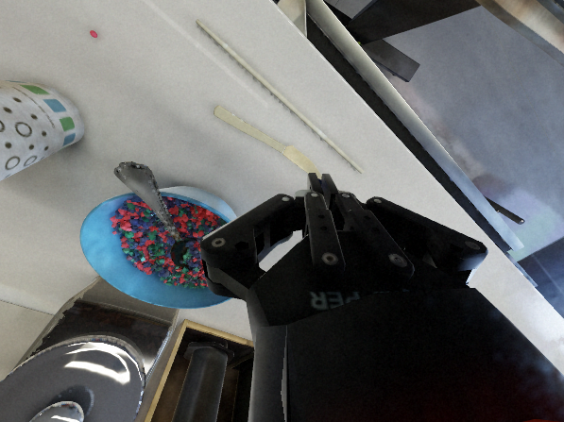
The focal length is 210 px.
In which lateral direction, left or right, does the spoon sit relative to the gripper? left
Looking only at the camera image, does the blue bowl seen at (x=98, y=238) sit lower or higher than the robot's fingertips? lower
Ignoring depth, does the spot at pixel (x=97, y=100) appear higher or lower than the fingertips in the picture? higher
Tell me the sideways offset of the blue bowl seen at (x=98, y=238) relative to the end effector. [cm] left by 22.8 cm
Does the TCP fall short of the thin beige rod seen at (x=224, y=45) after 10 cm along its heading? no
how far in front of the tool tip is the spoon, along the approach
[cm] approximately 0.5 cm
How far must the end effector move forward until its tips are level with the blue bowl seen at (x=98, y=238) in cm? approximately 2.8 cm
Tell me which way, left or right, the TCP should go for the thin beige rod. left
